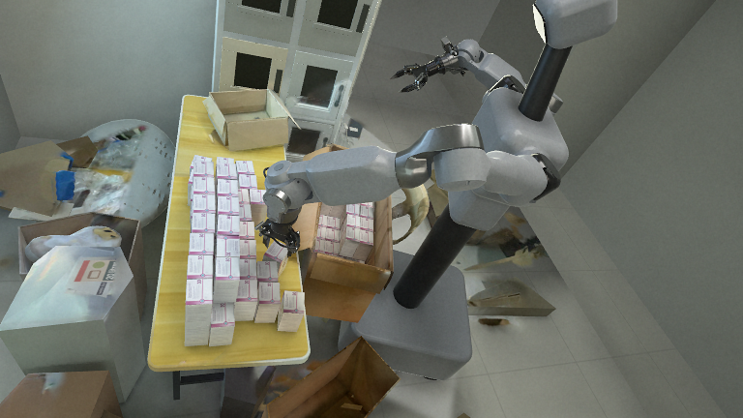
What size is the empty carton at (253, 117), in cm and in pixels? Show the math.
Physical size ≈ 27.5 cm
Edges: (212, 122), (289, 113)
Size in pixels = sqrt((289 - 212)^2 + (122 - 113)^2) = 78 px
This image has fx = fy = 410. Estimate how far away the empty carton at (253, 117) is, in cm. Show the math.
Distance = focal length * physical size / size in pixels = 410 * 27.5 / 78 = 144.6 cm
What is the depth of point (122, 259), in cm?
112.0
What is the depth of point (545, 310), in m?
2.21
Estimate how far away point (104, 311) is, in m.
1.01
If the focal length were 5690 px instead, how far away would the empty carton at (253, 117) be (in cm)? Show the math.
Distance = focal length * physical size / size in pixels = 5690 * 27.5 / 78 = 2006.1 cm
